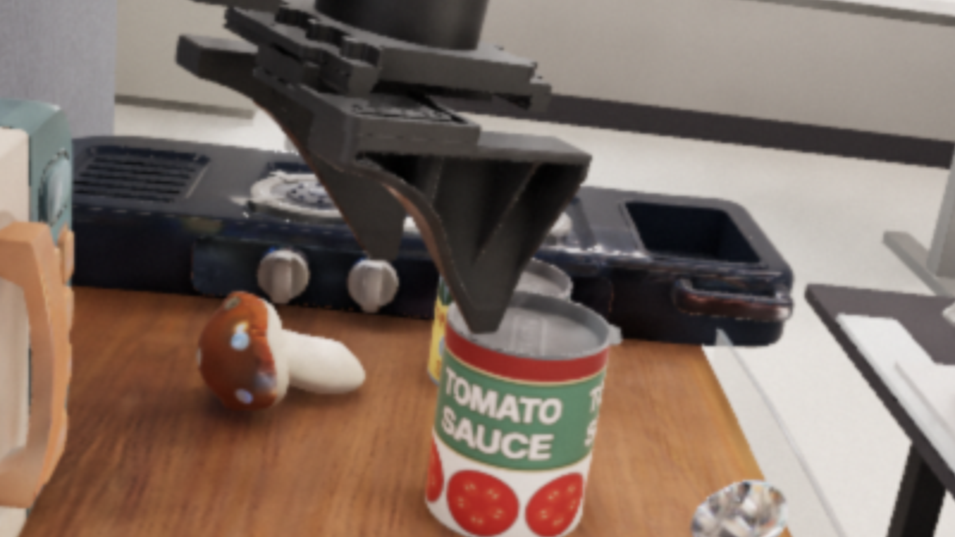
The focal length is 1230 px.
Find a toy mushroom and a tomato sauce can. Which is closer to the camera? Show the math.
Toy mushroom: at (235, 337), depth ≈ 53.9 cm
Tomato sauce can: at (521, 478), depth ≈ 47.3 cm
Comparison: 47.3 < 53.9
Answer: tomato sauce can
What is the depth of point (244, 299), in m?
0.553
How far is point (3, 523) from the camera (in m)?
0.419
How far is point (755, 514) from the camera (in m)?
0.438
